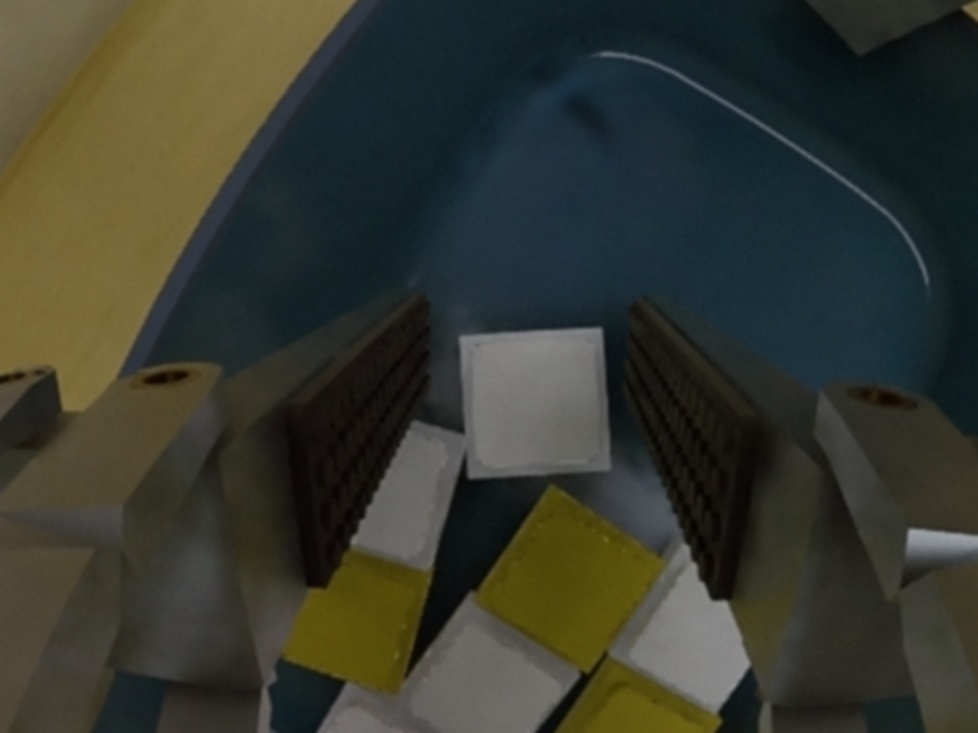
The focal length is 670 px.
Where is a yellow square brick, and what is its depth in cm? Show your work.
Pixel: (590, 584)
Endpoints: (531, 639), (609, 521)
Apparent size = sqrt((609 - 531)^2 + (639 - 521)^2) = 141 px
Physical size ≈ 3.1 cm
Depth = focal length * physical size / apparent size = 670 * 3.1 / 141 = 14.7 cm
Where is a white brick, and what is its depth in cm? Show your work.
Pixel: (558, 381)
Endpoints: (463, 407), (606, 398)
Apparent size = sqrt((606 - 463)^2 + (407 - 398)^2) = 143 px
Physical size ≈ 3.1 cm
Depth = focal length * physical size / apparent size = 670 * 3.1 / 143 = 14.5 cm
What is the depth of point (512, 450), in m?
0.14
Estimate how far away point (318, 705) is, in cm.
15.7
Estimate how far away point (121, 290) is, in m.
0.16
